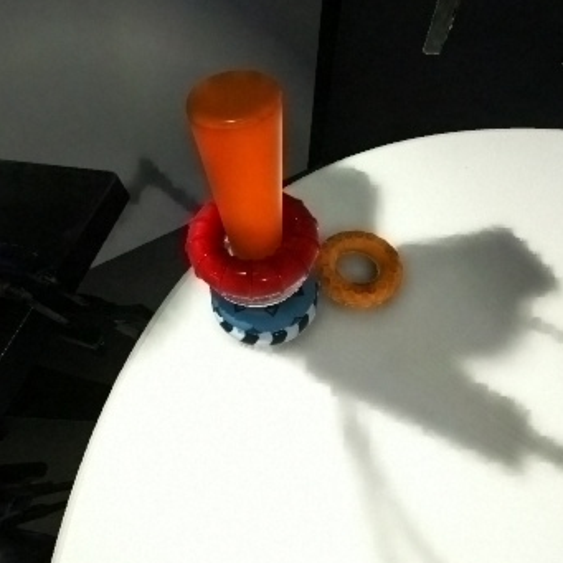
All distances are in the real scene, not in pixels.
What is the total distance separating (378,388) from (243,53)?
145.9cm

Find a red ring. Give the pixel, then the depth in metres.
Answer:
[288,266], 0.170 metres

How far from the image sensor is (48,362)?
4.142ft

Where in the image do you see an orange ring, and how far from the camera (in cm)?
[367, 293], 25.9 cm

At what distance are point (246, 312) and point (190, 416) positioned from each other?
106 millimetres

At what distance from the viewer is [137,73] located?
3.443 feet

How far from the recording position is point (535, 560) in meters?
0.183

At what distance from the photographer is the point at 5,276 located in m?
0.272

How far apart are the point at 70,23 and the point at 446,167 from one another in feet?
3.974

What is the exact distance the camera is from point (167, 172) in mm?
1397

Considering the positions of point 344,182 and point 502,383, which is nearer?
point 502,383

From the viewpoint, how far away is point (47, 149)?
1.043 meters

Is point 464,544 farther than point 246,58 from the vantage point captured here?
No

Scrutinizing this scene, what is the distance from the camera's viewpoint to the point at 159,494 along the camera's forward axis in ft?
0.640

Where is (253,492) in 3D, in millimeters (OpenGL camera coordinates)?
(-24, -165, -197)

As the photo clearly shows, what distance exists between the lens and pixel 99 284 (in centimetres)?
149.0

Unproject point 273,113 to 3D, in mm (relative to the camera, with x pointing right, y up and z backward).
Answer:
(-5, 65, -112)

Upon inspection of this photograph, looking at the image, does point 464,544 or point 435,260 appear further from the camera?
point 435,260

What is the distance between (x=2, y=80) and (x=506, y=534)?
1504 mm
